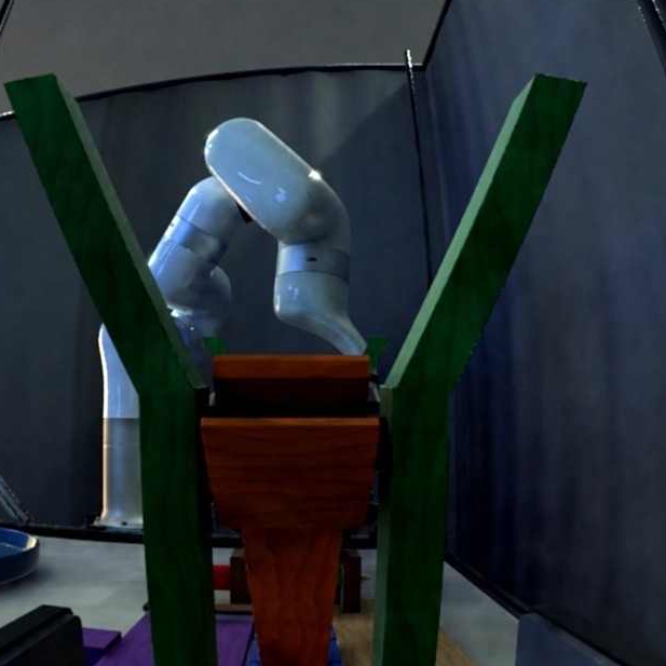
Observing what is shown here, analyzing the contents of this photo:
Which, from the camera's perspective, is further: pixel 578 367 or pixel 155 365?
pixel 578 367

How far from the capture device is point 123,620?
318mm

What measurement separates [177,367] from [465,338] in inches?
2.26

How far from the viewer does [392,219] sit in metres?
1.237

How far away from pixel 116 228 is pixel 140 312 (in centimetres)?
1.9

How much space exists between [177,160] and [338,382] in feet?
4.337

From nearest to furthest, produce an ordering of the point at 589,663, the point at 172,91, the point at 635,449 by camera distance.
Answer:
the point at 589,663, the point at 635,449, the point at 172,91

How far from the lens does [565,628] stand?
74 millimetres

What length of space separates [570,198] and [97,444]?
41.86 inches

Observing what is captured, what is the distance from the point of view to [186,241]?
72.2 centimetres

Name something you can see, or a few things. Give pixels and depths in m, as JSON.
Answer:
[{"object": "strut", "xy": [313, 479], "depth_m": 0.102}]

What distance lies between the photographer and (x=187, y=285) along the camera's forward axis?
0.738 m

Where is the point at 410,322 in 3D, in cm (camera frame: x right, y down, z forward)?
(16.8, -2.4, 118.4)

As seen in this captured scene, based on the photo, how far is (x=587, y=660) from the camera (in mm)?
62

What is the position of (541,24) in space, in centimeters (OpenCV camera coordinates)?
(30.7, -45.6, 68.2)

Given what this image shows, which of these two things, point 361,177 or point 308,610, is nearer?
point 308,610

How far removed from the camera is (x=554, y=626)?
0.078m

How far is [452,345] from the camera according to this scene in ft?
0.354
